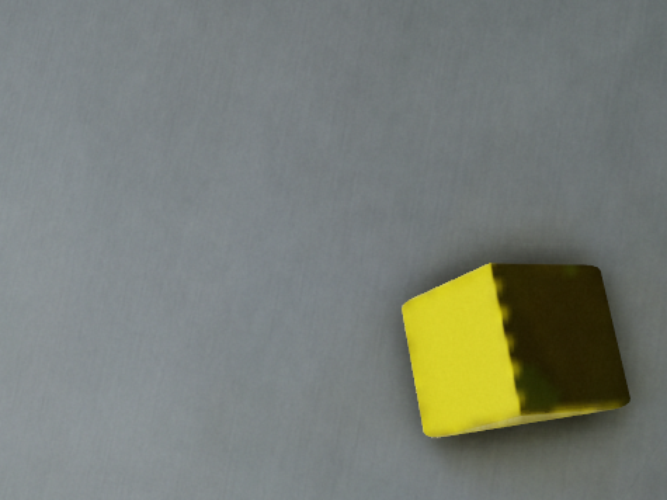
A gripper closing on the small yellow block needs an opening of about 3.9 cm.
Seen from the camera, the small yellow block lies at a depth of 19.5 cm.
